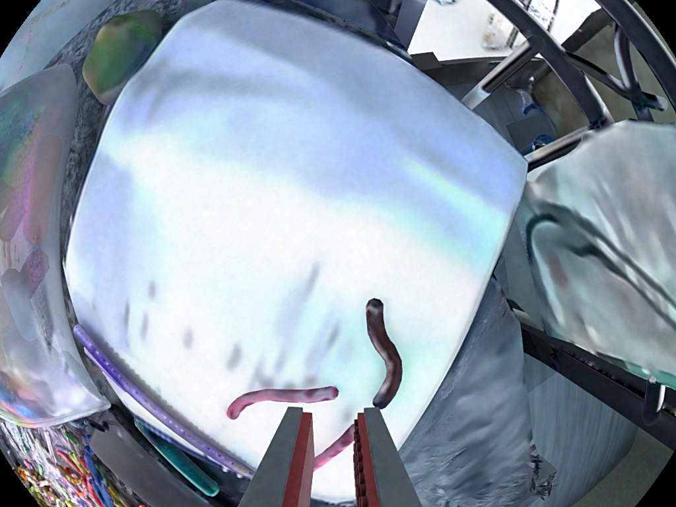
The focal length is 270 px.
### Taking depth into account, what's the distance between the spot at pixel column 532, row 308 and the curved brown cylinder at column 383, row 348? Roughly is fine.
About 16 cm.

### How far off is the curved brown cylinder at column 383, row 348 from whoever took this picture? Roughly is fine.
10 cm or so.

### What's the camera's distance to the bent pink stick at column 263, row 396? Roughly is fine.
Around 10 cm.

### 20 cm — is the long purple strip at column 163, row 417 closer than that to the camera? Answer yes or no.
yes

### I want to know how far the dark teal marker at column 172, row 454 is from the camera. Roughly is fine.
Estimated at 10 cm.

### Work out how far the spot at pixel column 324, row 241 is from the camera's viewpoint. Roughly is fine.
Its depth is about 10 cm.

